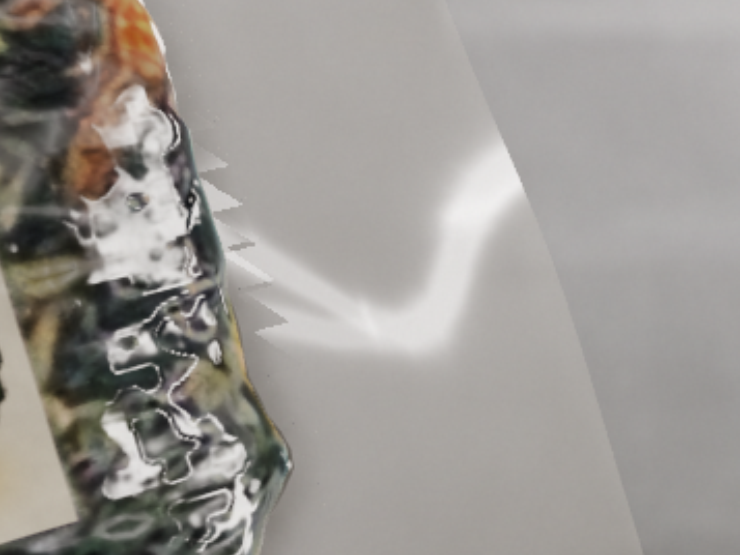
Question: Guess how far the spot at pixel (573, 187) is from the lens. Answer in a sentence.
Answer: The scene depth at the spot at pixel (573, 187) is 233 mm.

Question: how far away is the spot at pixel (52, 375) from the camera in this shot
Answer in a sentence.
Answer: The spot at pixel (52, 375) lies at roughly 193 mm from the camera.

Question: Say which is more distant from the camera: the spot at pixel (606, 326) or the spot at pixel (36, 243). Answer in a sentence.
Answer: Of the two, the spot at pixel (606, 326) and the spot at pixel (36, 243), the farther is the spot at pixel (606, 326).

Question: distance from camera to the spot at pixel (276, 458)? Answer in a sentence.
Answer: Along the camera's viewing axis, the spot at pixel (276, 458) is 201 mm out.

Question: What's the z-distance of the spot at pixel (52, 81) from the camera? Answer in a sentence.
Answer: From the viewpoint of this photo, the spot at pixel (52, 81) is 205 mm away.

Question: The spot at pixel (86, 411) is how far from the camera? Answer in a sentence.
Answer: Measured from the camera, the spot at pixel (86, 411) is 193 mm away.

